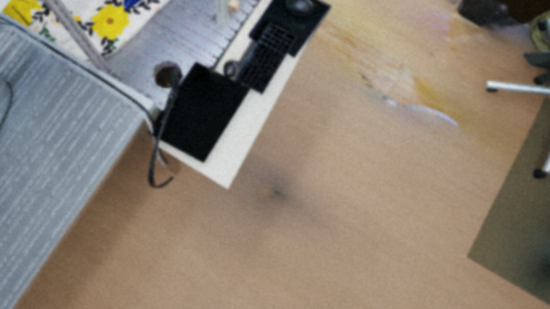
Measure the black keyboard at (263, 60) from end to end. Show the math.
Actual size ≈ 24.5 cm
Edge pixels: (247, 87), (283, 29)
Apparent size = √((283 − 247)² + (87 − 29)²) = 68 px
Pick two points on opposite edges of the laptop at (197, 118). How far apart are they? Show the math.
Actual size ≈ 29.6 cm
Edge pixels: (180, 150), (222, 74)
Apparent size = √((222 − 180)² + (150 − 74)²) = 87 px
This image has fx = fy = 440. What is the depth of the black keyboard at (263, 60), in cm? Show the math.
Distance from the camera = focal length × actual size / apparent size = 440 × 24.5 / 68 = 158.5 cm
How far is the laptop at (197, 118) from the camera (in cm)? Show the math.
Distance from the camera = focal length × actual size / apparent size = 440 × 29.6 / 87 = 149.7 cm
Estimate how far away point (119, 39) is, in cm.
155.8
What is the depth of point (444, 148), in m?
2.216
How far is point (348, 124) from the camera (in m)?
2.255
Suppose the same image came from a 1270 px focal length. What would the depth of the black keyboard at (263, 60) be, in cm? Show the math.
Distance from the camera = focal length × actual size / apparent size = 1270 × 24.5 / 68 = 457.6 cm
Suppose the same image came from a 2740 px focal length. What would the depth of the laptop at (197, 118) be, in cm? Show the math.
Distance from the camera = focal length × actual size / apparent size = 2740 × 29.6 / 87 = 932.2 cm
